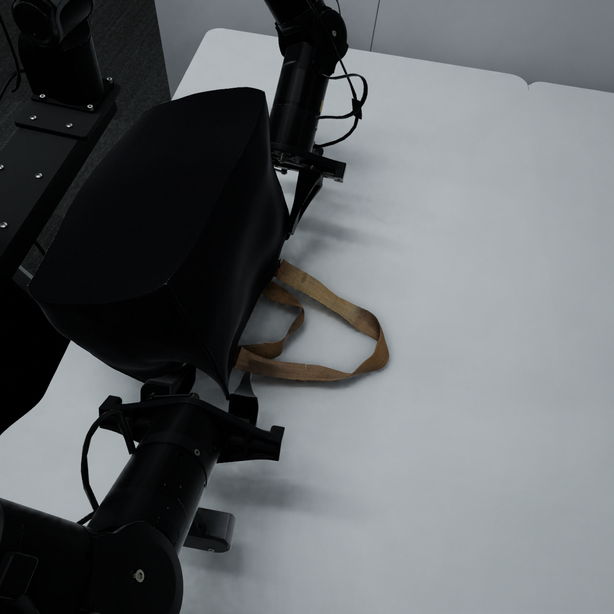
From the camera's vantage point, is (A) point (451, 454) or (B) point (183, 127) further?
(A) point (451, 454)

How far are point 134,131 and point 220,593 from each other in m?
0.451

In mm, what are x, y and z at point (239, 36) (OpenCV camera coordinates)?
(-125, -498, 943)

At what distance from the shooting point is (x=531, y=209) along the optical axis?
746 mm

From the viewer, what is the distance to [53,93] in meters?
0.732

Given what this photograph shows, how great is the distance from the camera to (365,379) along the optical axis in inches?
22.69

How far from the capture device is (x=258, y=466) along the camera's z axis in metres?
0.515

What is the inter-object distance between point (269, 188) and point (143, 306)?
0.653ft

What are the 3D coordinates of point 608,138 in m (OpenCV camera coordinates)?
(0.501, -0.279, 0.851)

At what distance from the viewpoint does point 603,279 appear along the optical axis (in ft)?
2.235

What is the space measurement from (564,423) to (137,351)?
17.93 inches

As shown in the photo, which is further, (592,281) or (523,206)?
(523,206)

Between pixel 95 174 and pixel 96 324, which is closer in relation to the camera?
pixel 96 324

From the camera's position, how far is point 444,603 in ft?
1.508

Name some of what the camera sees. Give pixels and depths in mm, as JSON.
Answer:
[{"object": "black bag", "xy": [215, 234], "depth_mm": 397}]

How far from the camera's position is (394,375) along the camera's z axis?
0.582 metres

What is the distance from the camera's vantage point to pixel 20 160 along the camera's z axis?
685mm

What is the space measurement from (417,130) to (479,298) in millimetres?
328
